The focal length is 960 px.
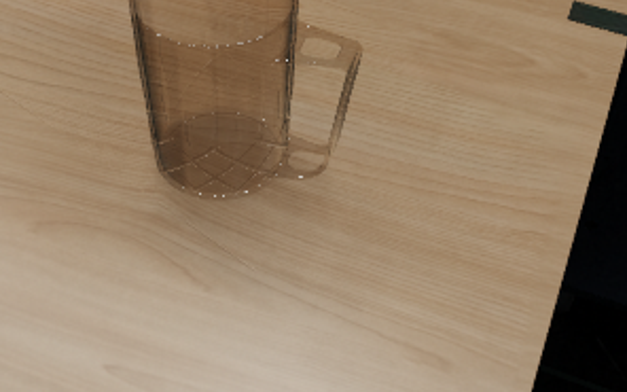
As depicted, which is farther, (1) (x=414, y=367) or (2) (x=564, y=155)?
(2) (x=564, y=155)

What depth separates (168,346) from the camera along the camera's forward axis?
42.6 centimetres

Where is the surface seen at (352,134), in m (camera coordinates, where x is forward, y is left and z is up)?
(0.526, -0.021, 0.033)

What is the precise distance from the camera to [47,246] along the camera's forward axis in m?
0.463

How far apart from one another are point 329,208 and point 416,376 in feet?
0.345

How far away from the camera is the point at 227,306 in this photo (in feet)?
1.452

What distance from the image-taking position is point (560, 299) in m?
1.063

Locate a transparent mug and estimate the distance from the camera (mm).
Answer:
(236, 138), 455 mm

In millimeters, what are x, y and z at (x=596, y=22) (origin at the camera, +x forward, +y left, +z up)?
(601, -171, 105)

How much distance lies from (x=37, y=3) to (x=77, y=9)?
0.027 metres

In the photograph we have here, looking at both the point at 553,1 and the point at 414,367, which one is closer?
the point at 414,367

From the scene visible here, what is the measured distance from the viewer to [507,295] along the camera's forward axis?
1.490 feet

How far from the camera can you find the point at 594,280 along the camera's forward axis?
3.077 ft

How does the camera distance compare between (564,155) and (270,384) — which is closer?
(270,384)

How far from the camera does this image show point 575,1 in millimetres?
615

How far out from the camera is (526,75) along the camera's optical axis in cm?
56.5

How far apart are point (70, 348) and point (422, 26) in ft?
0.978
